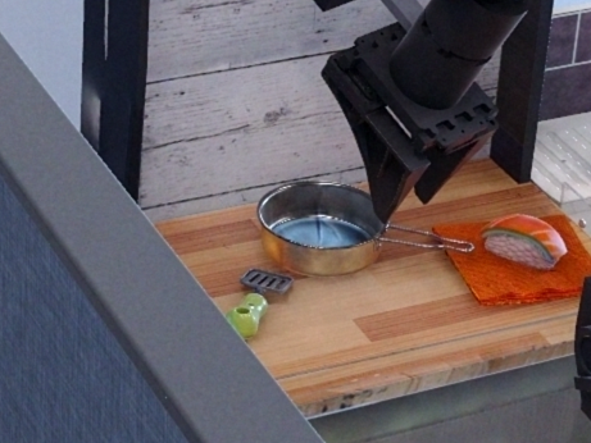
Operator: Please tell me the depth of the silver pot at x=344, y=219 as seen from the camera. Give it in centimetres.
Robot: 172 cm
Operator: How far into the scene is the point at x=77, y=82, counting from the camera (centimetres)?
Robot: 230 cm
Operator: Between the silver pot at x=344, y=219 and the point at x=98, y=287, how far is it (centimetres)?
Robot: 55 cm
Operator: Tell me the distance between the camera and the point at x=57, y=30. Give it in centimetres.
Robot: 225 cm
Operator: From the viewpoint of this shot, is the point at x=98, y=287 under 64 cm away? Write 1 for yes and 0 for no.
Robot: 0
